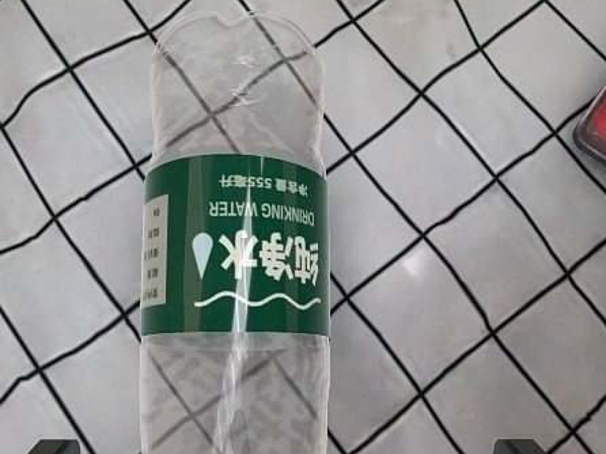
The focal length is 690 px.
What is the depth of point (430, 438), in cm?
25.7
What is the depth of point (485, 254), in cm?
26.3
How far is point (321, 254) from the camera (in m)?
0.224
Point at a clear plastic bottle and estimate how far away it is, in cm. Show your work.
Pixel: (249, 222)
Opposite edges: (140, 319), (330, 319)
Apparent size = 330 − 140 = 190 px
Physical size ≈ 6.0 cm
Distance from the camera = focal length × physical size ÷ apparent size = 690 × 6.0 ÷ 190 = 21.8 cm
